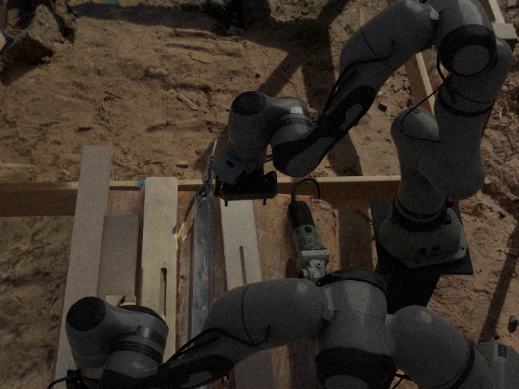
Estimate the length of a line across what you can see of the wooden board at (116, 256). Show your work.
True size ≈ 8.9 cm
Opposite edges: (100, 256), (136, 258)
Size in the image = √((136 - 100)² + (258 - 256)²) = 36 px
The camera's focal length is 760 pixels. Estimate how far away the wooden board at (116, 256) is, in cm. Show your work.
Depth = focal length × true size / size in the image = 760 × 8.9 / 36 = 187.9 cm
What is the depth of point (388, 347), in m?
1.158
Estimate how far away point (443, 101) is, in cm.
155.1
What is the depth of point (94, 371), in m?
1.390
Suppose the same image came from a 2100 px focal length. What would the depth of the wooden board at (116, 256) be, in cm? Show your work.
Depth = focal length × true size / size in the image = 2100 × 8.9 / 36 = 519.2 cm
